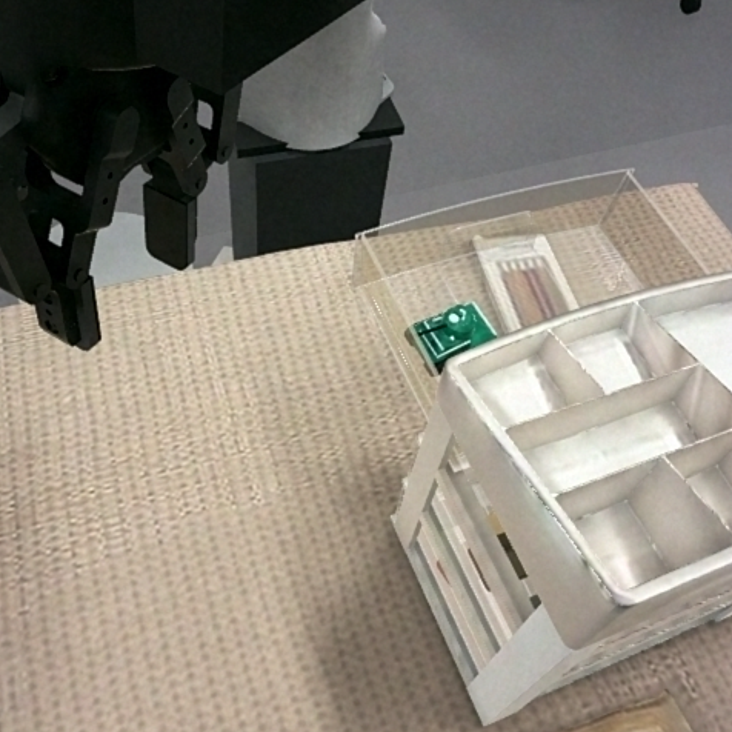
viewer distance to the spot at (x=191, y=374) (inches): 25.1
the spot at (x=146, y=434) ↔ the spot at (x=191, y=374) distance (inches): 2.4
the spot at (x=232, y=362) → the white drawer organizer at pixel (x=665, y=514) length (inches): 14.7
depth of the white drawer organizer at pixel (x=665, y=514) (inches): 14.8
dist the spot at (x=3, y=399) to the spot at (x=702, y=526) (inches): 19.4
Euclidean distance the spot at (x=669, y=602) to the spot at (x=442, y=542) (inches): 6.9
